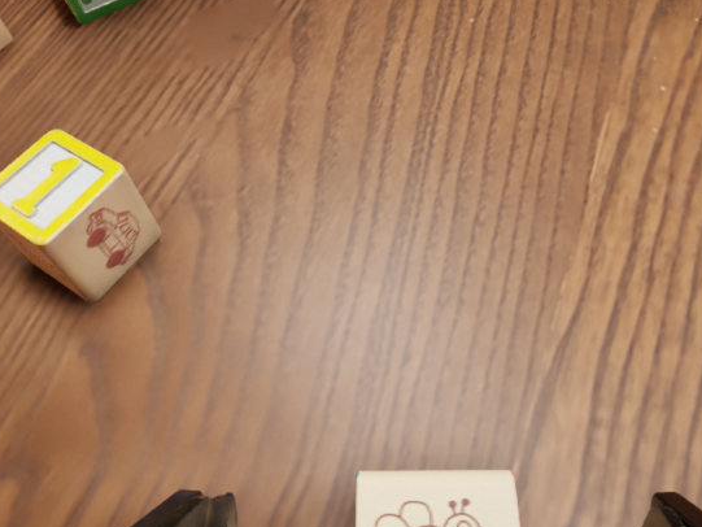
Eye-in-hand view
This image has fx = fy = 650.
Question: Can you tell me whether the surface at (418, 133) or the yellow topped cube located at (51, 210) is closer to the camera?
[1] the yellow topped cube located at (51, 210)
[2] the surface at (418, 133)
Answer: [1] the yellow topped cube located at (51, 210)

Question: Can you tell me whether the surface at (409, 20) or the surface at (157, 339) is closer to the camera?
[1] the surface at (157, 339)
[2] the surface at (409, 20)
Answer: [1] the surface at (157, 339)

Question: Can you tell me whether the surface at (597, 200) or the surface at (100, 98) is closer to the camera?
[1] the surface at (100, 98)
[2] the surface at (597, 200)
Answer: [2] the surface at (597, 200)

